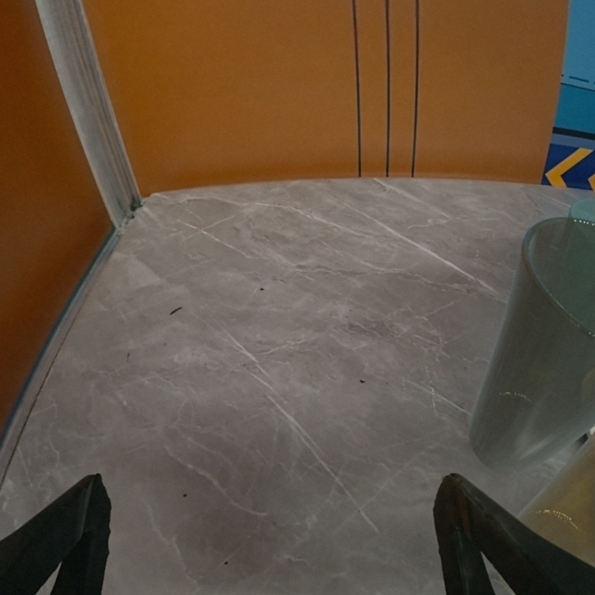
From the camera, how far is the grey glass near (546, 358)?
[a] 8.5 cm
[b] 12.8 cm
b
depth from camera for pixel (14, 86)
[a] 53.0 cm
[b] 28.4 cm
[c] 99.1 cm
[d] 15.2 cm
b
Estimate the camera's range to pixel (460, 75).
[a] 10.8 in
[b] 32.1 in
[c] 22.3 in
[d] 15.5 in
d
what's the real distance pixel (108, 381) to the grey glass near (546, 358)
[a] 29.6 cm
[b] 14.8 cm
a
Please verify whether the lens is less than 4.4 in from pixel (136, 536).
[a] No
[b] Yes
a
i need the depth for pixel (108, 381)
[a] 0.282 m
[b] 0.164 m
a
